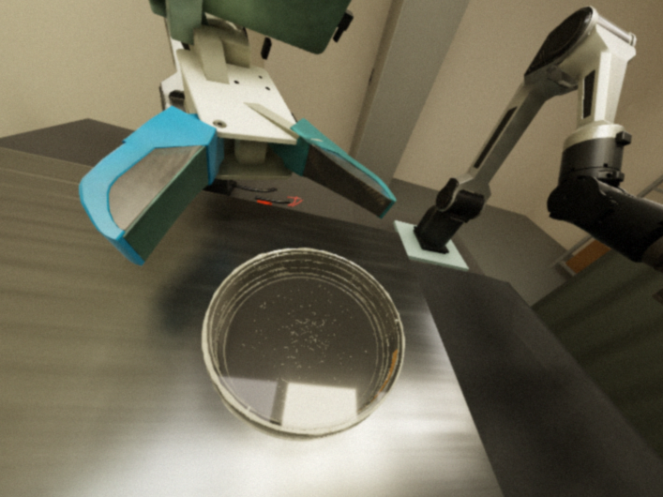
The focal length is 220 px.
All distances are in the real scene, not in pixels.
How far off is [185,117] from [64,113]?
31.63 inches

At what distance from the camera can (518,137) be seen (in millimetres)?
424

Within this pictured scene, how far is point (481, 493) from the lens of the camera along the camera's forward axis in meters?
0.091

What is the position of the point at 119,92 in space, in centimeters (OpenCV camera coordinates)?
(-67.3, -49.5, 75.6)

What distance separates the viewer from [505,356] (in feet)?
1.097

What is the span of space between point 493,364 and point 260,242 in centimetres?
38.0

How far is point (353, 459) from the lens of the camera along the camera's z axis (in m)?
0.091

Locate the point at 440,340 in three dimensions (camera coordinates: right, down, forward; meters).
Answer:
(0.076, 0.064, 0.147)

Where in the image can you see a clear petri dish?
(279, 349)

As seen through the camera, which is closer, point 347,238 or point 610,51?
point 347,238

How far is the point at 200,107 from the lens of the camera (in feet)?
0.481

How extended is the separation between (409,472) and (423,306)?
100mm

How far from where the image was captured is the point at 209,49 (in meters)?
0.163

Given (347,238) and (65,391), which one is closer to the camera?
(65,391)

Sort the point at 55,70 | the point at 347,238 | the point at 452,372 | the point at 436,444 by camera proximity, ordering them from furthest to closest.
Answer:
1. the point at 55,70
2. the point at 347,238
3. the point at 452,372
4. the point at 436,444

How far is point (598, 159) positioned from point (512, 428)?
35.1 centimetres

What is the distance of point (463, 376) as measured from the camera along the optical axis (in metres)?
0.292

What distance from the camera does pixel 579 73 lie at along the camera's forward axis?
0.310 m
